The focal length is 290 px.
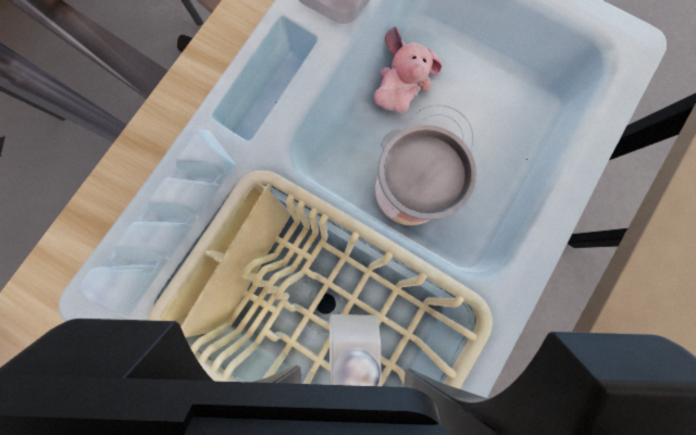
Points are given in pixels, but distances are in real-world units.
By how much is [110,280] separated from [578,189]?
0.303m

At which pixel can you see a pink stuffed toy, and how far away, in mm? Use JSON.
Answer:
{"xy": [407, 67], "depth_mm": 231}

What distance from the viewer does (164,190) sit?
0.177m

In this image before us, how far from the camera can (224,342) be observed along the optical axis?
7.63 inches

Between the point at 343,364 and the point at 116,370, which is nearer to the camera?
the point at 116,370

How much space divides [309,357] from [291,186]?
0.441 ft

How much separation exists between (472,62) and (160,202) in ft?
0.926

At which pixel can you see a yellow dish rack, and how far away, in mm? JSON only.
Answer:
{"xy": [244, 248], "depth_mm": 198}

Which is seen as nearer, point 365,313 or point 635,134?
point 365,313

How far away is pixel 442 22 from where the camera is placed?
269mm

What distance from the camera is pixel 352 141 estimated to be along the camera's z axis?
10.24 inches

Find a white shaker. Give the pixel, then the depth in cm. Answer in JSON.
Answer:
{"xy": [353, 347], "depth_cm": 17.4}

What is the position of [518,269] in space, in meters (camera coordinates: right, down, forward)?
(0.111, 0.034, 0.190)

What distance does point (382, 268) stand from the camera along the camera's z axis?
243 millimetres

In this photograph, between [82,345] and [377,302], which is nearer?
[82,345]

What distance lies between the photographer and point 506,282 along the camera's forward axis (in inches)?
7.42

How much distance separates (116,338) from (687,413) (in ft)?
0.264

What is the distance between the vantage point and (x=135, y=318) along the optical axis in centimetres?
18.7

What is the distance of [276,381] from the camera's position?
4.14 inches

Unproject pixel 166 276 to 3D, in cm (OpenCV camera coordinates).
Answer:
(-11.8, 3.9, 19.0)
